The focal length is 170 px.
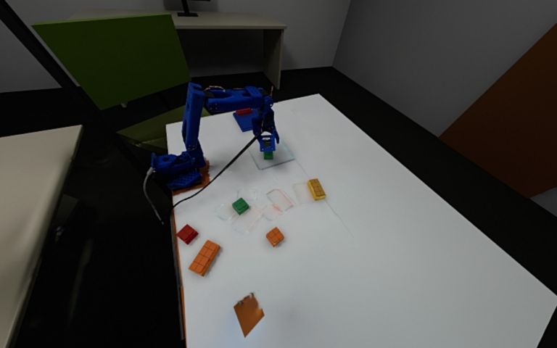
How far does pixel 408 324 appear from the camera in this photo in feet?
1.073

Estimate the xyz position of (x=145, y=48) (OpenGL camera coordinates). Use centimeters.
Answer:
(-73.3, 68.9, -91.7)

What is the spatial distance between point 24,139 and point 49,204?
368 mm

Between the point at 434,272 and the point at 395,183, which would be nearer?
the point at 434,272

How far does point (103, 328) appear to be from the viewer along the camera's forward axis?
0.800m

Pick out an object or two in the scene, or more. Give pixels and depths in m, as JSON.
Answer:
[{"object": "green chair", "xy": [99, 51], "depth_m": 0.795}]

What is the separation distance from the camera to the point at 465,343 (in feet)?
1.037

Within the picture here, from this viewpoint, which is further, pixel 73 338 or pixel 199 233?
pixel 73 338

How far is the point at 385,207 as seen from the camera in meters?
0.491

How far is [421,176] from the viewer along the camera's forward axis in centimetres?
159.4

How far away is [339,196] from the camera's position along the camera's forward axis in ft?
1.647

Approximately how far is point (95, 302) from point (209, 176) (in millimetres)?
1037

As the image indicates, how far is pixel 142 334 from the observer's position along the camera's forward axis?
796mm

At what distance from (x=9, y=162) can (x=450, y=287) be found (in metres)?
1.272

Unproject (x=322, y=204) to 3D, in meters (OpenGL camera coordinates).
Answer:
(0.127, -0.089, -0.480)

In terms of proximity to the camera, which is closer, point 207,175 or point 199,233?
point 199,233

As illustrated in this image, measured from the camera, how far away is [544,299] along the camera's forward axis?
1.224 ft

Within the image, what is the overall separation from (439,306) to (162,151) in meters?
1.249
